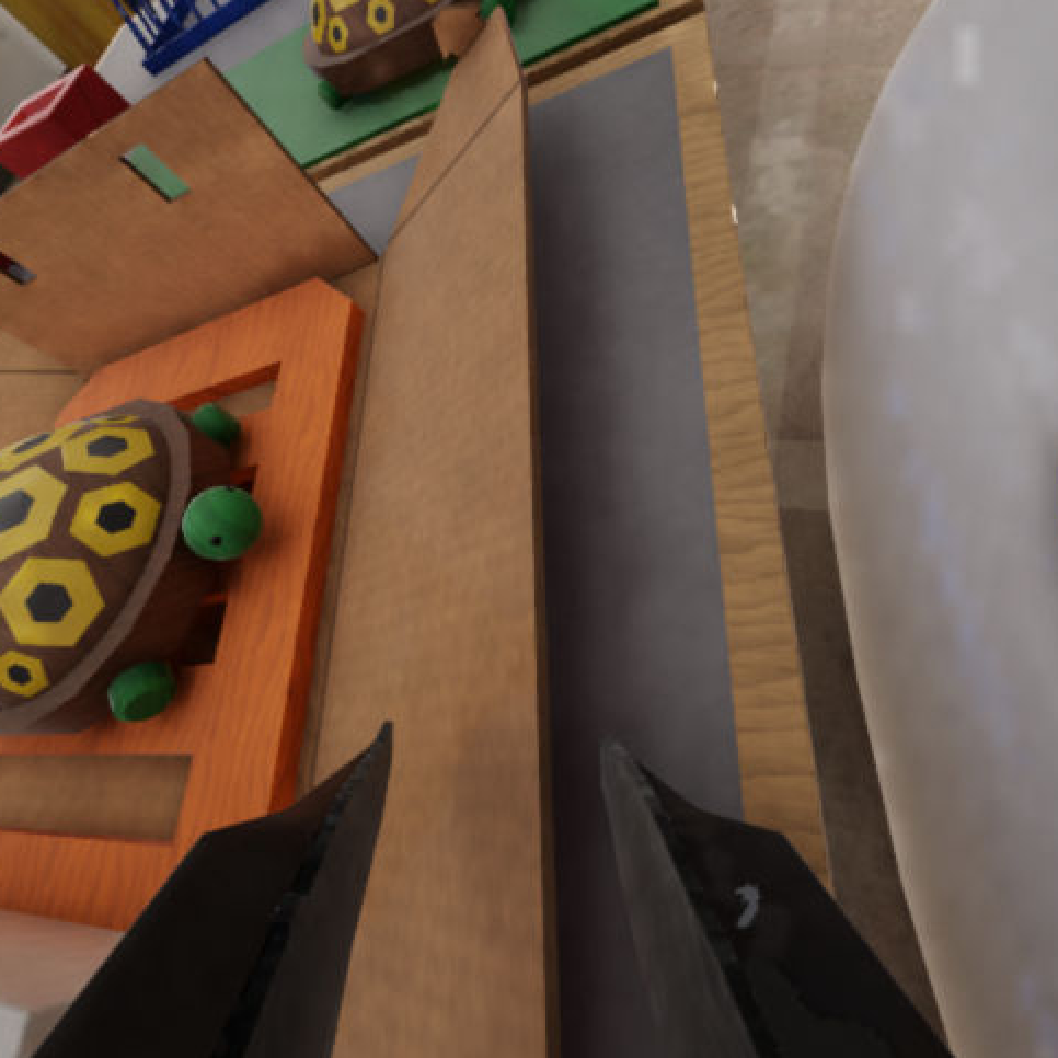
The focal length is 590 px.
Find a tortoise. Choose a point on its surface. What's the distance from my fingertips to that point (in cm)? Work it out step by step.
Where the fingertips would meet: at (493, 750), depth ~ 9.3 cm
Tortoise: at (134, 539), depth ~ 15.8 cm
Forward = object depth - fingertip depth = 15.8 - 9.3 = 6.5 cm
Right of the fingertips ~ -9.7 cm
Down from the fingertips ~ -2.3 cm
Total distance = sqrt(forward**2 + right**2 + down**2) = sqrt(6.5**2 + (-9.7)**2 + (-2.3)**2) = 11.9 cm
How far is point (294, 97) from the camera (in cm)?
33.7
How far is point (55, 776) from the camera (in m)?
0.183
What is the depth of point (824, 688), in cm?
30.4
